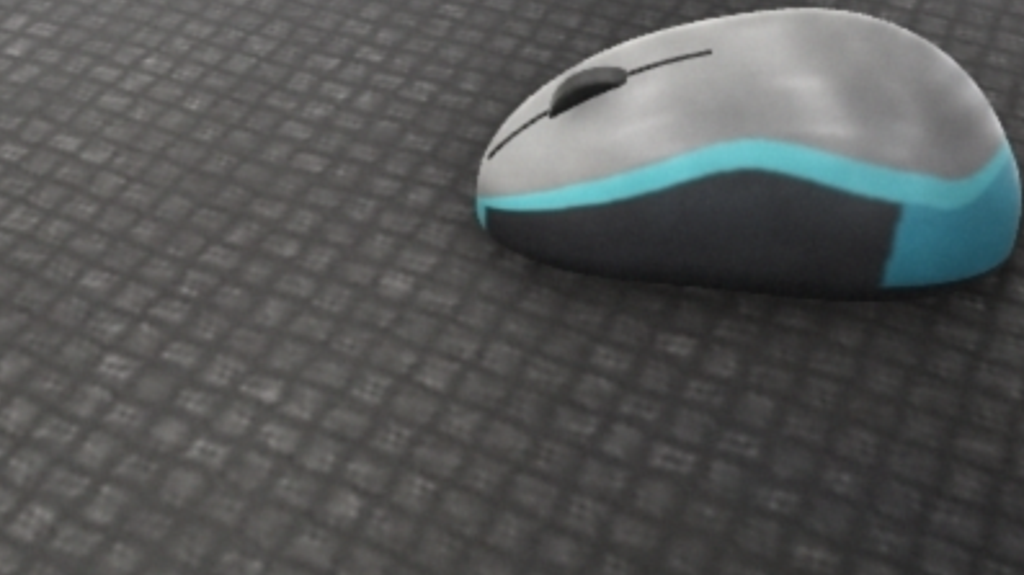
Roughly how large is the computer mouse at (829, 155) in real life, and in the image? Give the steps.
Actual span ≈ 8.8 cm
Endpoints: (505, 123), (1018, 174)
Span in pixels = √((1018 - 505)² + (174 - 123)²) = 516 px
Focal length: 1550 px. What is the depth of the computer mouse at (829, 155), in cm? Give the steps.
Depth = focal length × actual span / span in pixels = 1550 × 8.8 / 516 = 26.4 cm
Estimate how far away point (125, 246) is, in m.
0.29
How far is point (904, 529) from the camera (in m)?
0.23
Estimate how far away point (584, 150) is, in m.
0.27
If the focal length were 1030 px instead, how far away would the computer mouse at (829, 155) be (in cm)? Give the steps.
Depth = focal length × actual span / span in pixels = 1030 × 8.8 / 516 = 17.6 cm
